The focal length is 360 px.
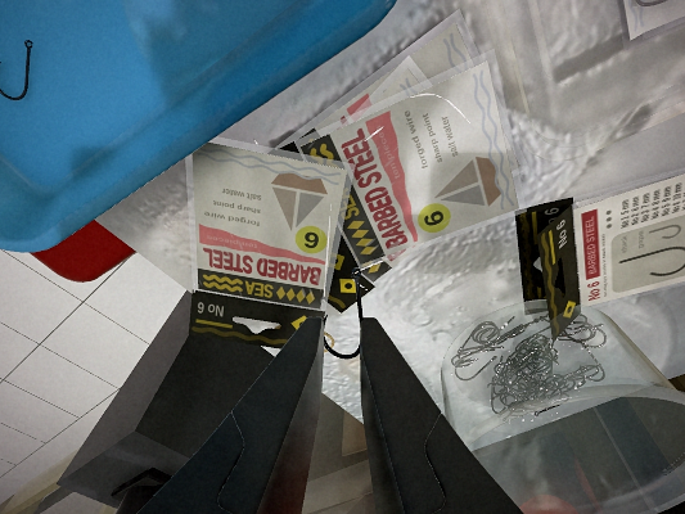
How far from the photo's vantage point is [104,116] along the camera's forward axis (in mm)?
153

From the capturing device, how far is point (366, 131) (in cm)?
14.4

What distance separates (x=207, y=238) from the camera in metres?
0.170

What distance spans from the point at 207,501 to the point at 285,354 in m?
0.032

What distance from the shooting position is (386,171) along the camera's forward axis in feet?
0.500

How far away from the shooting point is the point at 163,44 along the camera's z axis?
138mm

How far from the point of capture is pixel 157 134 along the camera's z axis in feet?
0.469

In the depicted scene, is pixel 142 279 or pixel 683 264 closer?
pixel 683 264

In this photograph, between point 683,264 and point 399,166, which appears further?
point 683,264

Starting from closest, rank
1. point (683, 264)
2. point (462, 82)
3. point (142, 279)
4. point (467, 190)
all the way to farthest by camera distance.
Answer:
point (462, 82), point (467, 190), point (683, 264), point (142, 279)

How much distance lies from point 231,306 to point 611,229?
0.193 metres

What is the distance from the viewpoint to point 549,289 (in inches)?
6.74

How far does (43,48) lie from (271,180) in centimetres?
9.9

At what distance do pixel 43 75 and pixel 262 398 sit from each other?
0.166 meters

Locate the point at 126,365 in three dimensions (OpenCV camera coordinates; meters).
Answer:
(-0.828, 0.416, 1.391)

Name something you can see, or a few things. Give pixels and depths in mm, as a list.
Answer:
- black hook packet (541,212): 169 mm

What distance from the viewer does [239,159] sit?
0.487 ft

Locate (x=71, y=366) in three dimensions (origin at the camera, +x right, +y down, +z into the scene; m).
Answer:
(-1.049, 0.424, 1.408)
